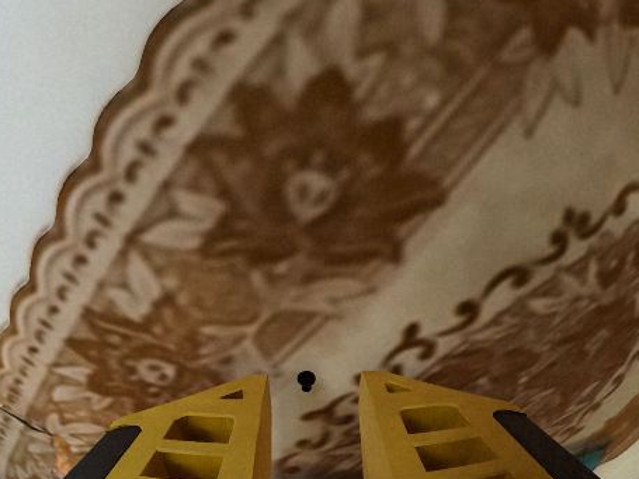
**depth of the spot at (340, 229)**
about 8 cm

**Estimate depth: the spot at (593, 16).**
about 7 cm

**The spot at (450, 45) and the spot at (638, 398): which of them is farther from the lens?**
the spot at (638, 398)

